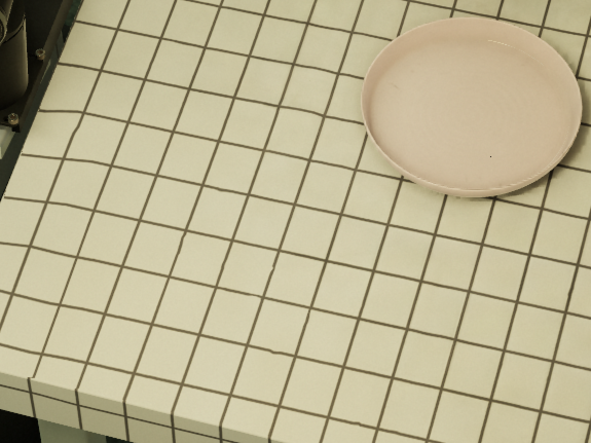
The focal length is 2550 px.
> Is pixel (366, 430) less than 4 feet away from where the picture was taken?
No
> Say how far pixel (477, 131) is from pixel (157, 110). Report lengths in feet. Number only.
1
> quick q: the pink plate at (512, 100) under 20 feet from the cam?
Yes
> Find the depth of pixel (157, 110). Report lengths in feet. Number only.
7
> i need the depth for pixel (270, 352)
Report lengths in feet. Number only.
7
> How far away from the viewer does pixel (90, 206) sit? Report lengths in feet. Number only.
7
> Is pixel (545, 180) in excess of 5 feet from the lens?
Yes
